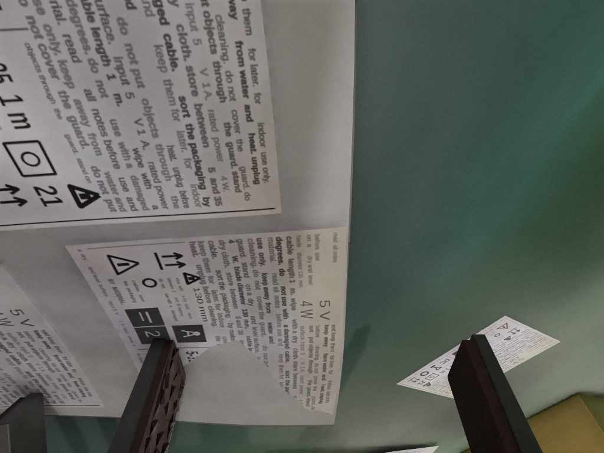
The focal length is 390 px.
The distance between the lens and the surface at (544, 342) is 0.238 metres.
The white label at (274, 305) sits 0.100 metres from the camera.
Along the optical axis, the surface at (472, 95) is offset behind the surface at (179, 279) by 0.026 metres.
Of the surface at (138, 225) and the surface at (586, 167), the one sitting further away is the surface at (586, 167).
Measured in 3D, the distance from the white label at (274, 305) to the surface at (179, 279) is 0.024 metres.
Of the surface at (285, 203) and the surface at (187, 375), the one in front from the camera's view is the surface at (285, 203).
